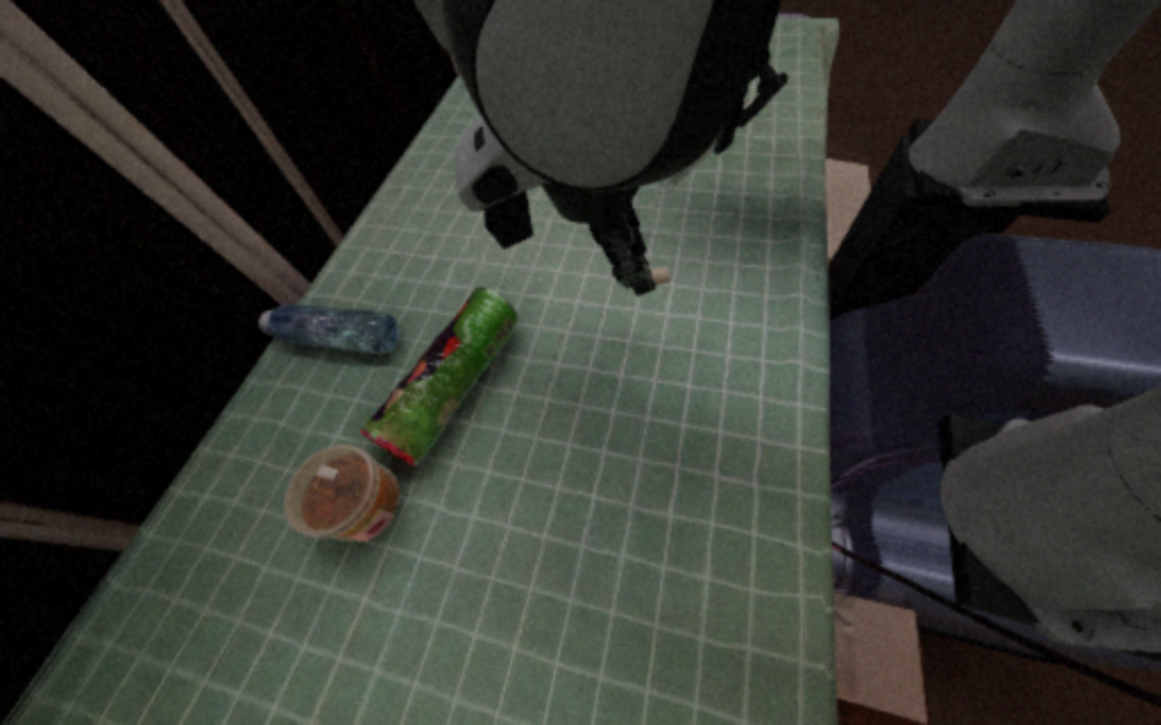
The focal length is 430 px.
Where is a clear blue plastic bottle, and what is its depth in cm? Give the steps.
Location: (359, 327)
Edge pixels: (268, 320), (398, 335)
Span in pixels = sqrt((398 - 268)^2 + (335 - 320)^2) = 131 px
True span ≈ 16.0 cm
Depth = focal length * true span / span in pixels = 430 * 16.0 / 131 = 52.5 cm
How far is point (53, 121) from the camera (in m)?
0.49
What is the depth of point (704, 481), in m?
0.43
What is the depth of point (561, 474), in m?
0.45
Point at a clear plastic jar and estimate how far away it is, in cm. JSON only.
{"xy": [384, 515], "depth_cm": 42.2}
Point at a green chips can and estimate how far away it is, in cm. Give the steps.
Location: (475, 329)
Edge pixels: (391, 443), (505, 301)
Span in pixels = sqrt((505 - 391)^2 + (443 - 301)^2) = 182 px
True span ≈ 19.6 cm
Depth = focal length * true span / span in pixels = 430 * 19.6 / 182 = 46.3 cm
